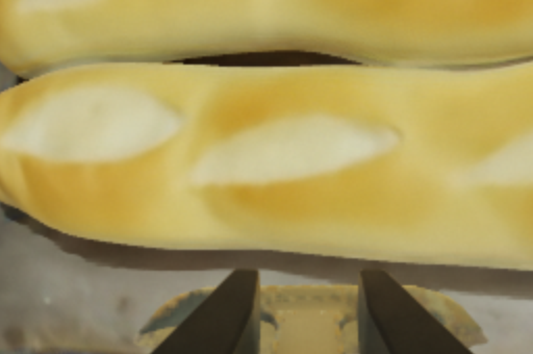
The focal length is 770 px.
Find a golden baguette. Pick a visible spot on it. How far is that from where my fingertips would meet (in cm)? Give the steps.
Where the fingertips would meet: pixel (318, 284), depth ≈ 12.6 cm
Golden baguette: pixel (384, 178), depth ≈ 26.1 cm
Forward = object depth - fingertip depth = 26.1 - 12.6 = 13.5 cm
Right of the fingertips ≈ 2.5 cm
Down from the fingertips ≈ -2.0 cm
Total distance = √(forward² + right² + down²) = √(13.5² + 2.5² + (-2.0)²) = 13.9 cm
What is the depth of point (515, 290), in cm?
29.3
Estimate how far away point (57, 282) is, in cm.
37.1
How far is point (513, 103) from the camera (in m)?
0.240
